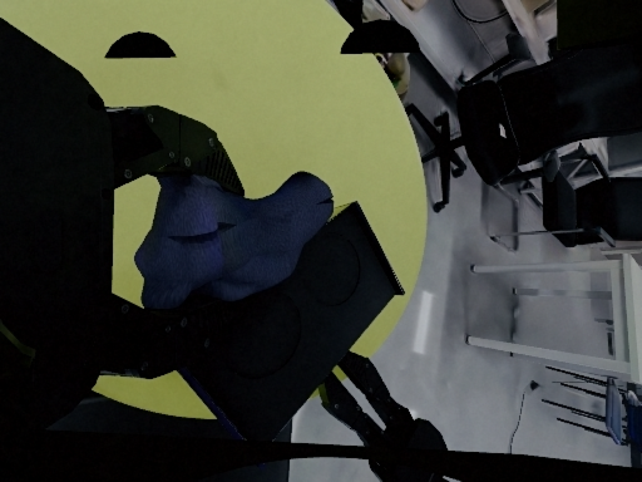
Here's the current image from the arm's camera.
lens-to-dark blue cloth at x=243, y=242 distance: 0.173 m
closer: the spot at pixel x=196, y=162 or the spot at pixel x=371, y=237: the spot at pixel x=196, y=162
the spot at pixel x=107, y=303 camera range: 0.073 m
